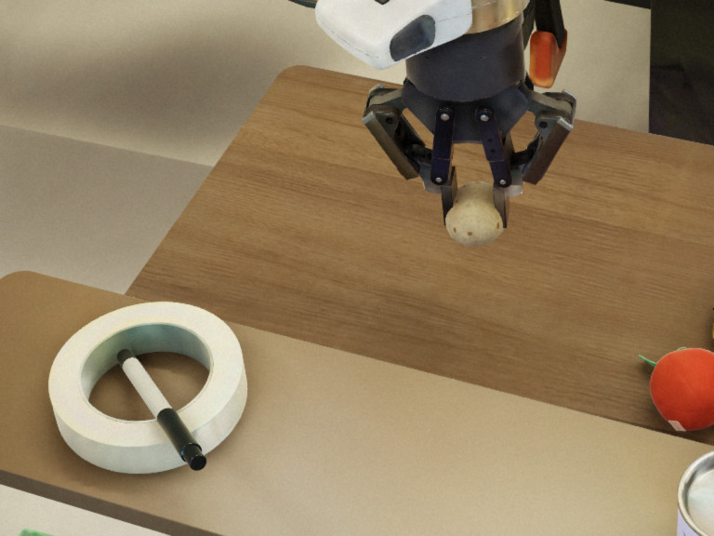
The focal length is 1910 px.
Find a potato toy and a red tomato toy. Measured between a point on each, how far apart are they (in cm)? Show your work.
Potato toy: at (466, 218), depth ≈ 126.1 cm
Red tomato toy: at (694, 380), depth ≈ 120.6 cm
Offset in the image plane ≈ 17.5 cm
Depth offset = 126.1 - 120.6 = 5.5 cm
Distance = √(offset in the image plane² + depth offset²) = √(17.5² + 5.5²) = 18.3 cm
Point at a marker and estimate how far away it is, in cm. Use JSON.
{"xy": [149, 397], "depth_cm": 108.0}
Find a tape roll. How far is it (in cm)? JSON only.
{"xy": [198, 342], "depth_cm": 112.4}
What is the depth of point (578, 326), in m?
1.315
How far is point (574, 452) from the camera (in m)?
1.066
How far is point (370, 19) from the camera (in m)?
1.116
